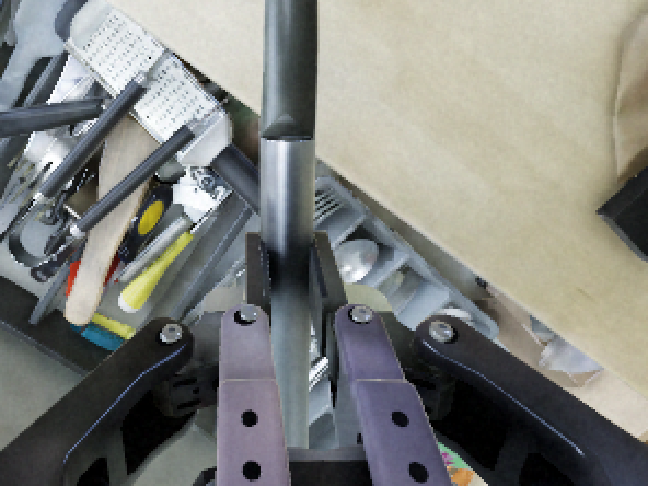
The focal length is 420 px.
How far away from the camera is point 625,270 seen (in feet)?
1.002

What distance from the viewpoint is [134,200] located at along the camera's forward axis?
0.355m

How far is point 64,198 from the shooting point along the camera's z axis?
376 millimetres

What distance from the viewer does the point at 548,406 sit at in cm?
10.0

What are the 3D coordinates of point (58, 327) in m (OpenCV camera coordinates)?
(-0.291, 0.085, 0.431)

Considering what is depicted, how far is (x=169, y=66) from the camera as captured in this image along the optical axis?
315 millimetres

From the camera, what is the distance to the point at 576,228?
0.287 meters

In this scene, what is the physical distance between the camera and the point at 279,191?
129mm

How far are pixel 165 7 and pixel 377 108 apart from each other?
12.6 centimetres

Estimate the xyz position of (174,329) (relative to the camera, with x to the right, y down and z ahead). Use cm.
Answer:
(-3.7, 1.9, 10.0)

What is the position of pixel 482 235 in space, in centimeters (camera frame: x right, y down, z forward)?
(8.7, -1.2, 27.7)

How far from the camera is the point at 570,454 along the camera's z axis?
0.096 metres

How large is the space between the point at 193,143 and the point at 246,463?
1.029ft

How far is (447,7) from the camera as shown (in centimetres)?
21.5

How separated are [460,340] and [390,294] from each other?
37.9 centimetres
